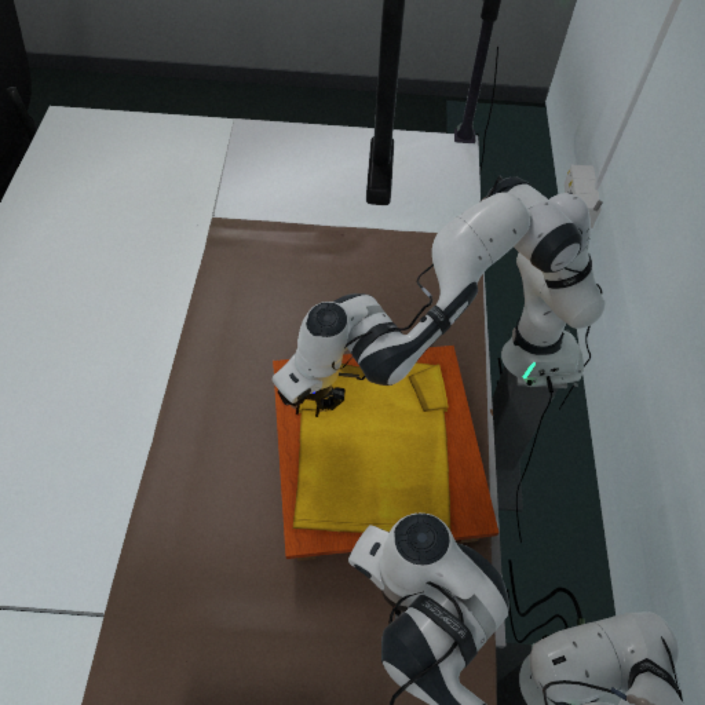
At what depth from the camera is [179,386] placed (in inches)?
66.11

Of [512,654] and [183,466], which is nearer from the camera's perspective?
[183,466]

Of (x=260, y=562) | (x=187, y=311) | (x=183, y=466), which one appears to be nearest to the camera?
(x=260, y=562)

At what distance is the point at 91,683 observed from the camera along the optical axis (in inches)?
51.60

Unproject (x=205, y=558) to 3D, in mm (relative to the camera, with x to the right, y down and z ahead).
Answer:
(-314, 441, 1453)

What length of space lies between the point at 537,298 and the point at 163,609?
3.608 feet

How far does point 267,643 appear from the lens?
135.8 cm

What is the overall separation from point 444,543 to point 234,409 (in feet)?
2.984

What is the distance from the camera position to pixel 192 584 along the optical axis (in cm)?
142.2

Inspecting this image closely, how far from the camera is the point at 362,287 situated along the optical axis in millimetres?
1876

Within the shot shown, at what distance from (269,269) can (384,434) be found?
2.141 ft

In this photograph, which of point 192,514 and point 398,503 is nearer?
point 398,503

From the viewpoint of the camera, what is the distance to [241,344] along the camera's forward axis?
1.758 metres

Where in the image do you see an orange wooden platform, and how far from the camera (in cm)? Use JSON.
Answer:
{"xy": [466, 479], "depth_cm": 145.2}

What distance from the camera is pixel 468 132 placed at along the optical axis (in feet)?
7.213

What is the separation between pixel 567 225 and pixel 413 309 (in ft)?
2.088

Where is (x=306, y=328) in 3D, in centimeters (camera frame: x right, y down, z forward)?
(-8.0, -4.2, 117.0)

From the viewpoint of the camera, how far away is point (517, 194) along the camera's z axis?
4.256 ft
